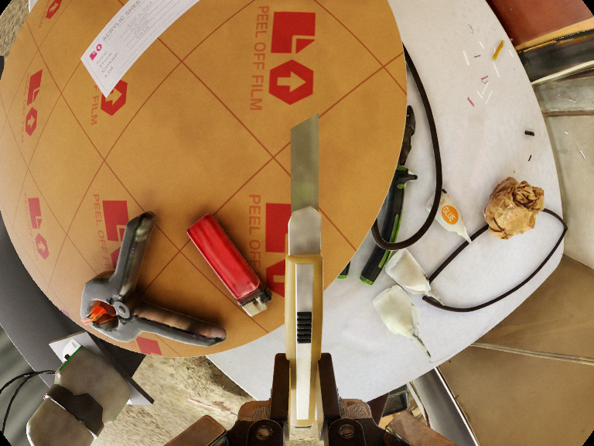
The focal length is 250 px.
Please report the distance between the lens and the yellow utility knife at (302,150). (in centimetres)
7.8
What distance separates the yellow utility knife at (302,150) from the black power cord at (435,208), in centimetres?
18.7
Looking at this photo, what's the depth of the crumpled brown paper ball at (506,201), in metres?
0.195
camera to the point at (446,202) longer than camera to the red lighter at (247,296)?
yes
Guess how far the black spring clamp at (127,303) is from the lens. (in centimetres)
15.7
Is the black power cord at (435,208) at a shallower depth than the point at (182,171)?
no
